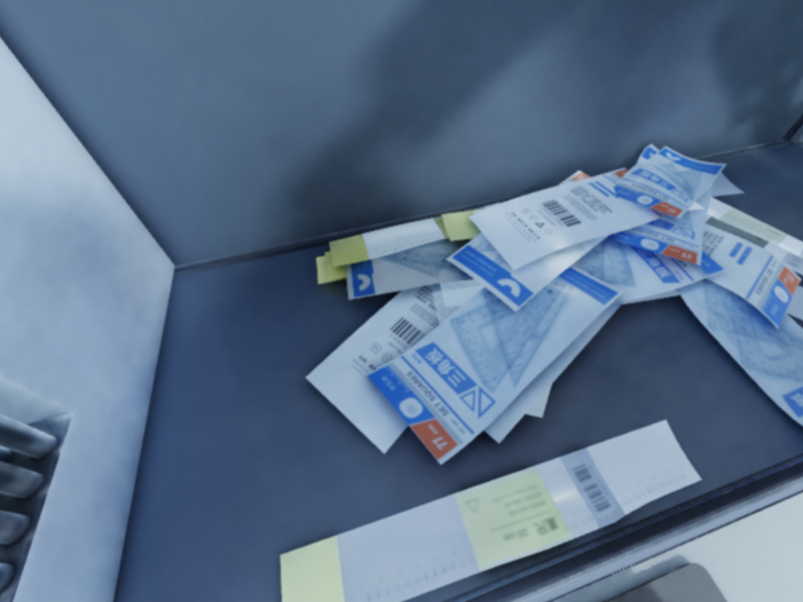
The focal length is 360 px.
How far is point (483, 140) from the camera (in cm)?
34.5
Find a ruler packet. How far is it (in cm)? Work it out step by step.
Pixel: (546, 505)
Endpoints: (281, 600), (684, 453)
Span in the image = √((684 − 281)² + (600 − 453)²) = 429 px
Physical span ≈ 24.8 cm
Distance from the camera = focal length × physical span / span in the image = 360 × 24.8 / 429 = 20.8 cm
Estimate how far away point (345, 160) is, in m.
0.318
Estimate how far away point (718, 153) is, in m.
0.462
